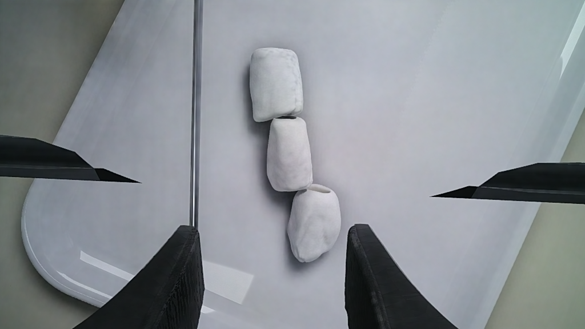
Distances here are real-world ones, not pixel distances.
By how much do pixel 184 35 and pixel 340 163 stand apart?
0.268 feet

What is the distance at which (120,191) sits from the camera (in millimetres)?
200

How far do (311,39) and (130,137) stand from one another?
8.3cm

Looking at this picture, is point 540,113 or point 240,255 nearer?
point 240,255

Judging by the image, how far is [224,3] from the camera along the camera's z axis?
0.204 m

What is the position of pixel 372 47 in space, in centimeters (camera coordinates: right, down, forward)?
(3.4, -4.9, 21.5)

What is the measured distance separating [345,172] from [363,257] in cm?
9.9

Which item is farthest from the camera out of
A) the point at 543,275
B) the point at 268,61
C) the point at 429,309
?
the point at 543,275

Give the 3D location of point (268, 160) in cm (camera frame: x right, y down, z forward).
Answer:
(-1.0, -0.2, 20.0)

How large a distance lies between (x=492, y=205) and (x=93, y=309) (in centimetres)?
17.6

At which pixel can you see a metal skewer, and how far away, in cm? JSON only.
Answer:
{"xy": [197, 100], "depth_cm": 14.3}

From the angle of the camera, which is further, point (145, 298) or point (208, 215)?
point (208, 215)

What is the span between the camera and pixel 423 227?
0.224 meters

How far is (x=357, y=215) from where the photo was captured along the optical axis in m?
0.217

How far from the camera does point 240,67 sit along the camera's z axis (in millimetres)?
206

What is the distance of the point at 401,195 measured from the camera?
0.221 m

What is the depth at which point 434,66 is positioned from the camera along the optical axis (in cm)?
22.1

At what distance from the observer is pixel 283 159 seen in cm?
19.2
